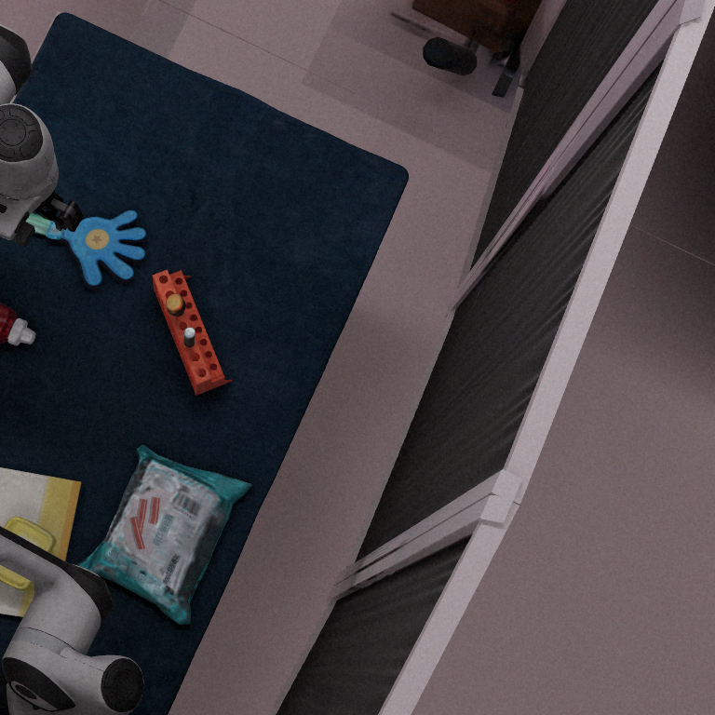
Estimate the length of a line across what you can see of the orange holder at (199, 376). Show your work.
Actual size ≈ 19.2 cm
Edges: (166, 270), (213, 388)
Size in the image = √((213 − 166)² + (388 − 270)²) = 127 px
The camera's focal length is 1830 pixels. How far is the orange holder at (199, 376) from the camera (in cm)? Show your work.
Depth = focal length × actual size ÷ size in the image = 1830 × 19.2 ÷ 127 = 276.7 cm
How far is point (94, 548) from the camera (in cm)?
272.0
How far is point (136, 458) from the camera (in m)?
2.747
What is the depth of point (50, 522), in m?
2.709
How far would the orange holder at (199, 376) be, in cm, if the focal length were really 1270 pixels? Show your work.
Depth = focal length × actual size ÷ size in the image = 1270 × 19.2 ÷ 127 = 192.0 cm
